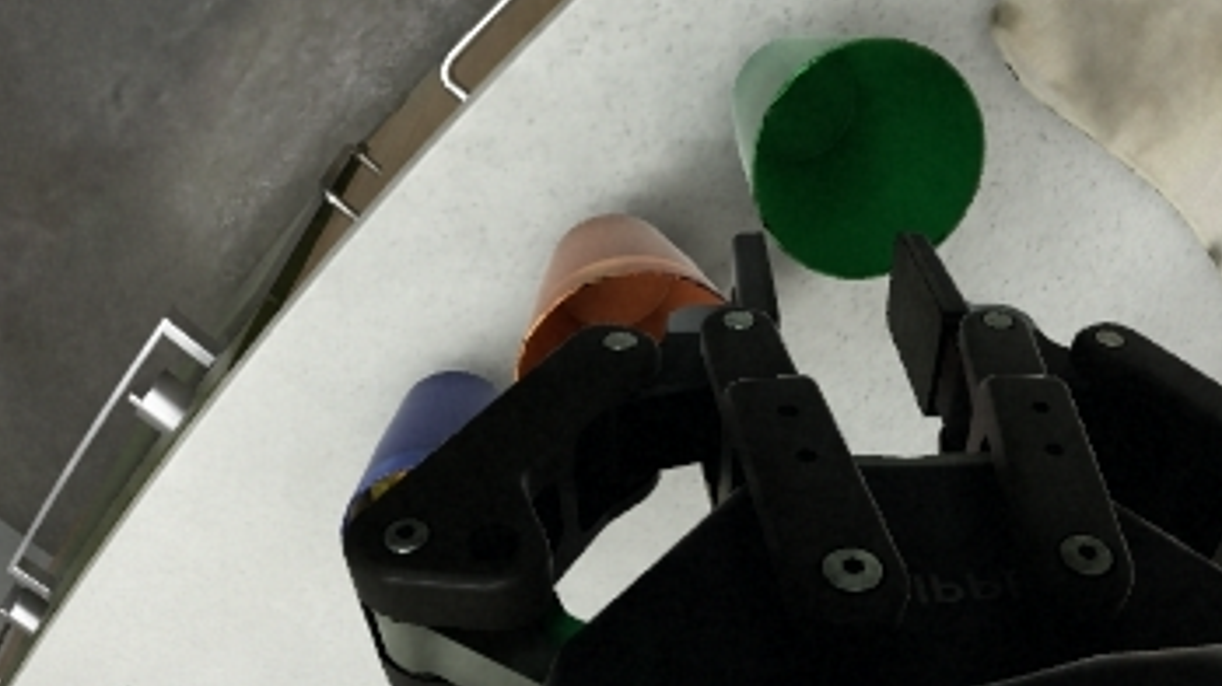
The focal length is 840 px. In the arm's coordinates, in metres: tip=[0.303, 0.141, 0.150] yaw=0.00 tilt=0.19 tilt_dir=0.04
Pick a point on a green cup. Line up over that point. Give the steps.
Green cup: pixel (828, 190)
Going straight down, the gripper lands at: (687, 96)
Offset right in the picture: about 0.049 m
Offset up in the picture: about -0.031 m
Picture right, in the arm's axes = (cos(yaw), sin(yaw)) = (cos(0.00), sin(0.00)) = (1.000, 0.000)
Picture up, in the arm's axes = (-sin(yaw), cos(yaw)) = (0.000, 1.000)
Move = offset right * picture right + offset up * picture up = 0.049 * (1.000, 0.000) + (-0.031) * (0.000, 1.000) = (0.049, -0.031) m
Goal = tip + move = (0.303, 0.141) + (0.049, -0.031) = (0.352, 0.110) m
Length of the move = sqrt(0.049^2 + (-0.031)^2) = 0.058 m
Lined up to begin with (within 0.02 m)? 0.058 >= 0.02, so no
